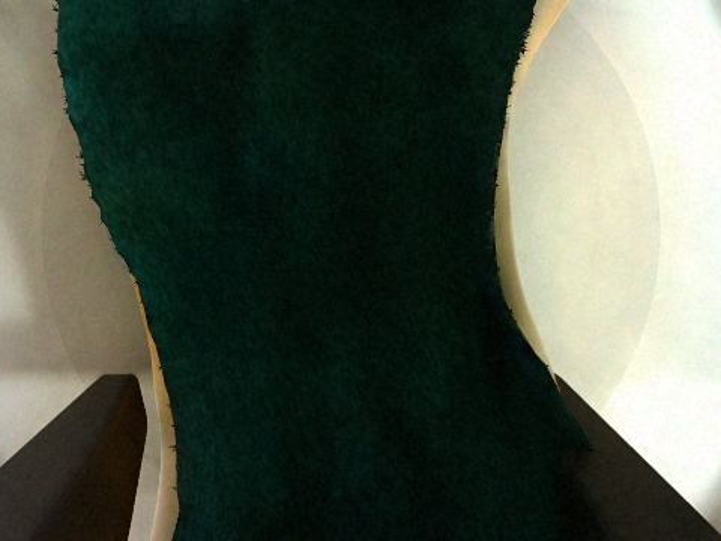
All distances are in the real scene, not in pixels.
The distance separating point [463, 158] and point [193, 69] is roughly 3.3 cm.
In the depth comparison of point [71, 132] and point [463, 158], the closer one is point [463, 158].
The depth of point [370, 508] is 7.4 cm.
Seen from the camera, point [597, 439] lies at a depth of 7.6 cm.
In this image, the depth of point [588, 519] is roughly 6.9 cm.
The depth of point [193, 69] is 8.0 cm.
